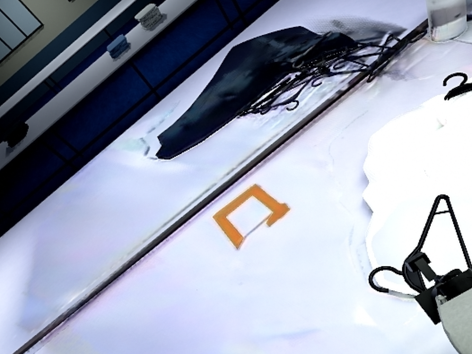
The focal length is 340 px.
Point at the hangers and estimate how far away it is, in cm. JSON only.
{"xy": [285, 86], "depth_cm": 195.5}
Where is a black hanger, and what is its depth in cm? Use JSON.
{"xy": [443, 196], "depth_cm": 90.4}
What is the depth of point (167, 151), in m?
2.25
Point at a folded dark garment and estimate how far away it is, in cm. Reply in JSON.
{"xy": [234, 97], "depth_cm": 213.3}
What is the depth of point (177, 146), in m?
2.21
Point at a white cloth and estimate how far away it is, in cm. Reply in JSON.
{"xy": [396, 159], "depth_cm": 116.9}
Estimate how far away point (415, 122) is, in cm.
117.2
